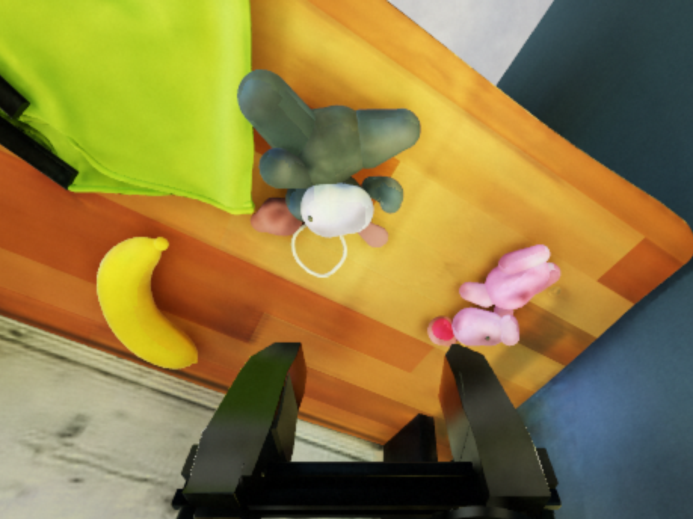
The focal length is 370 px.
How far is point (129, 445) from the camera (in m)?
0.21
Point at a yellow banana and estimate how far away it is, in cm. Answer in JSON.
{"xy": [120, 308], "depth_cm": 19.3}
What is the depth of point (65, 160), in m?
0.16
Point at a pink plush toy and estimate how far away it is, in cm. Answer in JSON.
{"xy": [514, 287], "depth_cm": 18.9}
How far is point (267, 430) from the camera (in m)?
0.10
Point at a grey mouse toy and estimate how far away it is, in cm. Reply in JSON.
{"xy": [319, 189], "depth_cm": 15.2}
